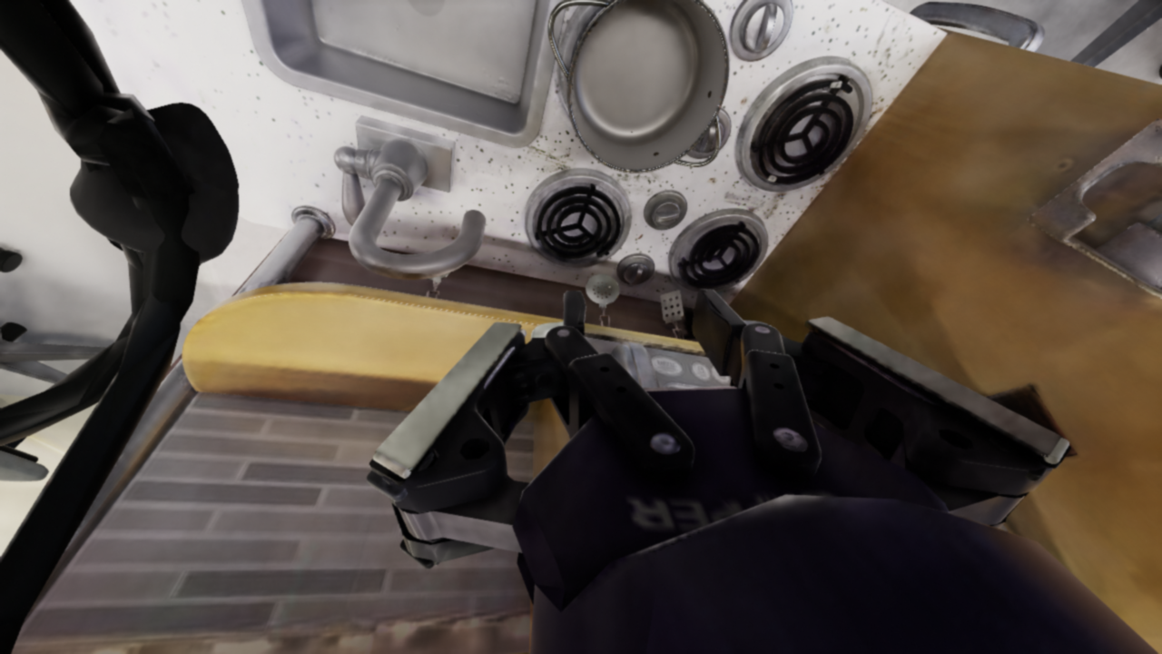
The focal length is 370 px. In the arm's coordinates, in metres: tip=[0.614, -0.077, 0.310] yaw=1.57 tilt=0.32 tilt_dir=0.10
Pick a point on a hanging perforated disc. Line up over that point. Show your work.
Hanging perforated disc: pixel (607, 279)
Spot straight below the gripper: (590, 108)
Gap right in the image: about 0.024 m
Gap up in the image: about -0.181 m
Image right, in the arm's axes = (cos(yaw), sin(yaw)) = (cos(1.57), sin(1.57)) = (0.001, 1.000)
Image up, in the arm's axes = (-sin(yaw), cos(yaw)) = (-1.000, 0.001)
Move = gap right * image right + gap up * image up = 0.024 * (0.001, 1.000) + (-0.181) * (-1.000, 0.001) = (0.181, 0.024) m
New position = tip + move = (0.614, -0.077) + (0.181, 0.024) = (0.795, -0.053) m
Distance to move = sqrt(0.181^2 + 0.024^2) = 0.183 m
Lined up to begin with (within 0.02 m)? 0.183 >= 0.02, so no
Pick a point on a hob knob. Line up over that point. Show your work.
Hob knob: pixel (773, 17)
Spot straight below the gripper: (590, 108)
Gap right in the image: about 0.155 m
Gap up in the image: about 0.069 m
Image right, in the arm's axes = (cos(yaw), sin(yaw)) = (cos(1.57), sin(1.57)) = (0.001, 1.000)
Image up, in the arm's axes = (-sin(yaw), cos(yaw)) = (-1.000, 0.001)
Move = gap right * image right + gap up * image up = 0.155 * (0.001, 1.000) + 0.069 * (-1.000, 0.001) = (-0.069, 0.155) m
New position = tip + move = (0.614, -0.077) + (-0.069, 0.155) = (0.545, 0.078) m
Distance to move = sqrt((-0.069)^2 + 0.155^2) = 0.170 m
Lined up to begin with (within 0.02 m)? 0.170 >= 0.02, so no
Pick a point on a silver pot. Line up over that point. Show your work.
Silver pot: pixel (658, 83)
Spot straight below the gripper: (590, 108)
Gap right in the image: about 0.064 m
Gap up in the image: about 0.021 m
Image right, in the arm's axes = (cos(yaw), sin(yaw)) = (cos(1.57), sin(1.57)) = (0.001, 1.000)
Image up, in the arm's axes = (-sin(yaw), cos(yaw)) = (-1.000, 0.001)
Move = gap right * image right + gap up * image up = 0.064 * (0.001, 1.000) + 0.021 * (-1.000, 0.001) = (-0.021, 0.064) m
New position = tip + move = (0.614, -0.077) + (-0.021, 0.064) = (0.593, -0.013) m
Distance to move = sqrt((-0.021)^2 + 0.064^2) = 0.067 m
Lined up to begin with (within 0.02 m)? 0.067 >= 0.02, so no
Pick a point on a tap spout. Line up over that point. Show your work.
Tap spout: pixel (371, 256)
Spot straight below the gripper: (590, 108)
Gap right in the image: about -0.172 m
Gap up in the image: about -0.047 m
Image right, in the arm's axes = (cos(yaw), sin(yaw)) = (cos(1.57), sin(1.57)) = (0.001, 1.000)
Image up, in the arm's axes = (-sin(yaw), cos(yaw)) = (-1.000, 0.001)
Move = gap right * image right + gap up * image up = -0.172 * (0.001, 1.000) + (-0.047) * (-1.000, 0.001) = (0.047, -0.172) m
New position = tip + move = (0.614, -0.077) + (0.047, -0.172) = (0.661, -0.249) m
Distance to move = sqrt(0.047^2 + (-0.172)^2) = 0.178 m
Lined up to begin with (within 0.02 m)? 0.178 >= 0.02, so no
